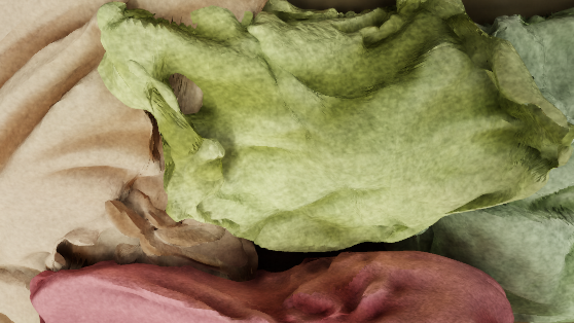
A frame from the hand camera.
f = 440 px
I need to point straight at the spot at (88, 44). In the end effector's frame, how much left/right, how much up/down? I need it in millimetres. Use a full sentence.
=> To center the spot at (88, 44) on the tool axis, the gripper moves 105 mm left and 62 mm up.
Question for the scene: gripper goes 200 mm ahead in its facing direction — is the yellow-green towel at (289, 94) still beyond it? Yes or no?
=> no
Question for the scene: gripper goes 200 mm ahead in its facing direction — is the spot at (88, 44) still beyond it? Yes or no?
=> no
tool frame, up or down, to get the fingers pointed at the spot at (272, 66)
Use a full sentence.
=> For pointing at the spot at (272, 66), the required vertical shift in the gripper's frame is up.
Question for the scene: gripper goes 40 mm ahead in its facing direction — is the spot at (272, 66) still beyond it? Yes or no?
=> yes
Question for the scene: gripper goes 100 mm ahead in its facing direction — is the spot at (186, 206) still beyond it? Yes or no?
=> no
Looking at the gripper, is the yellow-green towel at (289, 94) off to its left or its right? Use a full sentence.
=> In the photo, the yellow-green towel at (289, 94) is found to the left of the gripper.
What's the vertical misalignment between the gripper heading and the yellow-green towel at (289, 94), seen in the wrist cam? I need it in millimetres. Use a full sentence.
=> In the wrist view, the vertical jog that puts the tool tip in line with the yellow-green towel at (289, 94) is 43 mm up.
